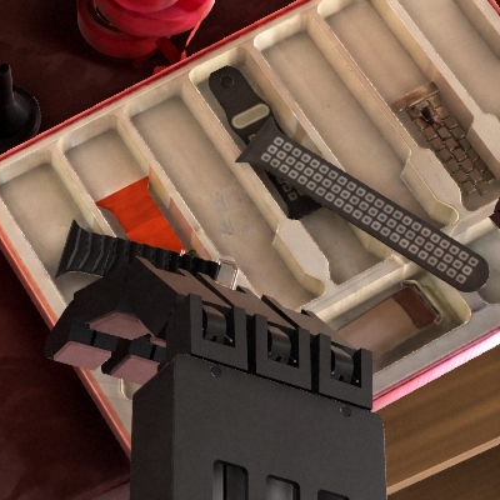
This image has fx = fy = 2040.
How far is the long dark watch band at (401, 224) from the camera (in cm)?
114.0
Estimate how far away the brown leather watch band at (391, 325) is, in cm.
112.9
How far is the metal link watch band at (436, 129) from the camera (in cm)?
123.8
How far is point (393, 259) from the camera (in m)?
1.118
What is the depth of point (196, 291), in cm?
91.1
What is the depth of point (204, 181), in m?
1.159
